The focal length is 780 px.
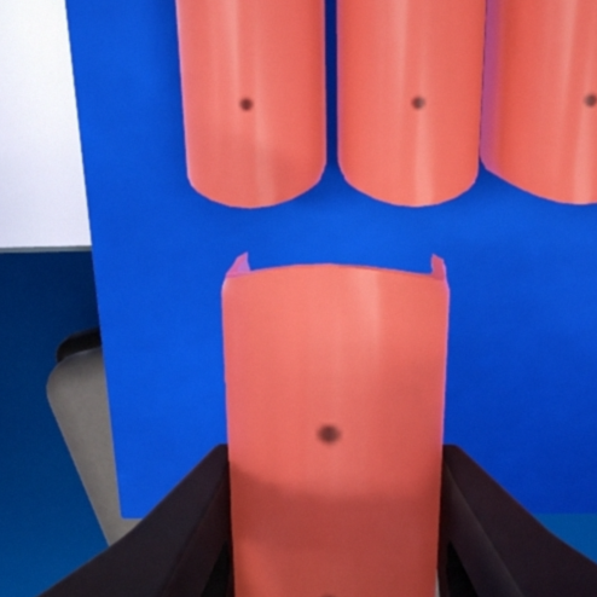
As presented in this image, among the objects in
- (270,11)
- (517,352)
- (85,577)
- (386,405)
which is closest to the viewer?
(85,577)

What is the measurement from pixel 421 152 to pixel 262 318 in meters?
0.08

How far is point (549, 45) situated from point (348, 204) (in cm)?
6.2

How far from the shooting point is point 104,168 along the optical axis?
0.653ft

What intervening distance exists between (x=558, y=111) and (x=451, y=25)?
2.9cm

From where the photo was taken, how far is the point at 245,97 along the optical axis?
0.530ft

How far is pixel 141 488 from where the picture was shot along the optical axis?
0.733 ft

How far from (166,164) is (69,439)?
0.78 metres

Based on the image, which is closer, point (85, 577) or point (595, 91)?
point (85, 577)

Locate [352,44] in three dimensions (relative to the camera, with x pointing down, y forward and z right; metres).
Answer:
(-0.053, 0.165, 0.011)

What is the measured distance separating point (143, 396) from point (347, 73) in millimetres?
104

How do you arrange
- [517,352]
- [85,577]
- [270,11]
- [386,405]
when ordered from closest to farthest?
[85,577]
[386,405]
[270,11]
[517,352]

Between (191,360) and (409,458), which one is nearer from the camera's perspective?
(409,458)

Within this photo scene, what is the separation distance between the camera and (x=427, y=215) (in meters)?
0.20

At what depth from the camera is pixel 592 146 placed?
0.531ft

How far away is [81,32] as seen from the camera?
0.19 m

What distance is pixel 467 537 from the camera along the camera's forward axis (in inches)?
3.67

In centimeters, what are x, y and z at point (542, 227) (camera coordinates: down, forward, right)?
(-1.8, 19.9, 6.3)

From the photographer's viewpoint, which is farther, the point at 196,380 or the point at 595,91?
the point at 196,380

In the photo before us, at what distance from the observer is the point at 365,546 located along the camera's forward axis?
0.10 meters

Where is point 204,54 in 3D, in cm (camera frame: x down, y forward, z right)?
(-5.0, 16.2, -1.9)

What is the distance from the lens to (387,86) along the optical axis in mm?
161

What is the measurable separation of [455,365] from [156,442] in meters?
0.09
